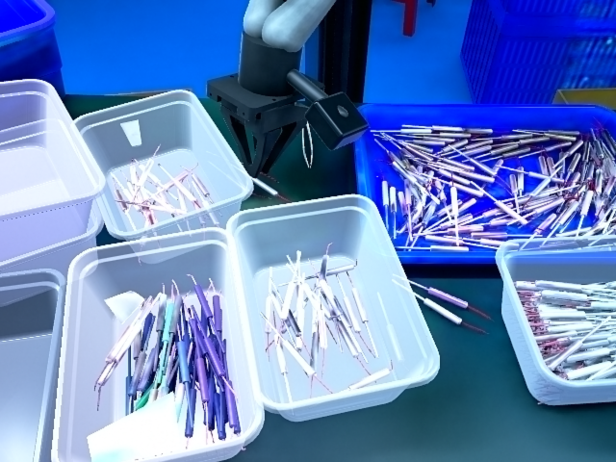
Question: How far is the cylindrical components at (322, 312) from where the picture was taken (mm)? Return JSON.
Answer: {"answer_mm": 483}

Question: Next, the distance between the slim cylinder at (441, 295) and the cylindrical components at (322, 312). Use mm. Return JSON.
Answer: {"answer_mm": 112}

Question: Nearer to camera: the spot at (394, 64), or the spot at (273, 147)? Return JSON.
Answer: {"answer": "spot at (273, 147)"}

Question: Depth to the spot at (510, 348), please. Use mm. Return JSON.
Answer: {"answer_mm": 479}

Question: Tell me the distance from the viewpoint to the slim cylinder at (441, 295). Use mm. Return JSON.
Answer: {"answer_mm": 509}

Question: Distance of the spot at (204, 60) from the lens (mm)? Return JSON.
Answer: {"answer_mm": 2226}

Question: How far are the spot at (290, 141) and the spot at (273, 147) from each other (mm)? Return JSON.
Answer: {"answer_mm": 20}

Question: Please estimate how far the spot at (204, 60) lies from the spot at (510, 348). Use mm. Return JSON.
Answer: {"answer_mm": 2001}

